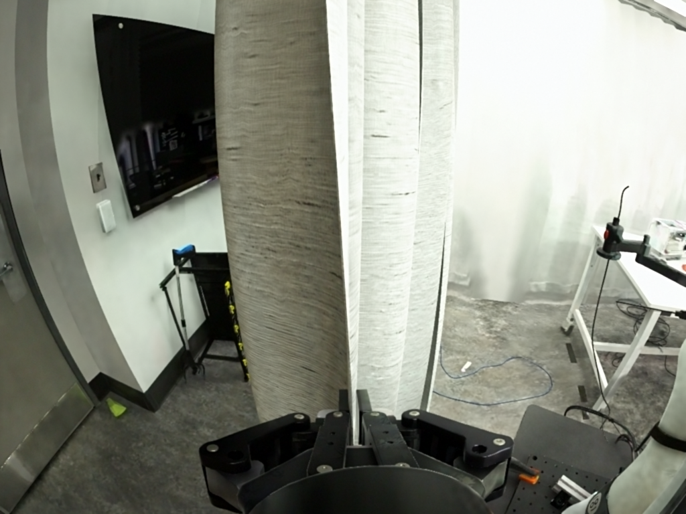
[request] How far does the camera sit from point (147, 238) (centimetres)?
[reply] 137.5
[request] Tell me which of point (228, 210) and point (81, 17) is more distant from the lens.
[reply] point (81, 17)
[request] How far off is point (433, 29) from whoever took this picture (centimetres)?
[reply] 33.2
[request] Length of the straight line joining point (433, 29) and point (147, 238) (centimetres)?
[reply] 149.3
